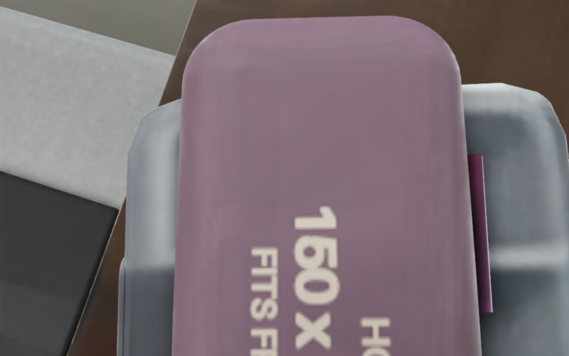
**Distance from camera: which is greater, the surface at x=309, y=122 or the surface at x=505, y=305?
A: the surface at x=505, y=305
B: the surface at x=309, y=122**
A: the surface at x=505, y=305

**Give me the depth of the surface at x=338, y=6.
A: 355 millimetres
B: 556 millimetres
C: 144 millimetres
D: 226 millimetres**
D: 226 millimetres

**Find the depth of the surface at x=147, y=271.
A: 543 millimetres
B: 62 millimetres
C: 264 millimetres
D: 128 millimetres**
D: 128 millimetres

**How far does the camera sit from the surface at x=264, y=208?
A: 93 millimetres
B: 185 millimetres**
A: 93 millimetres

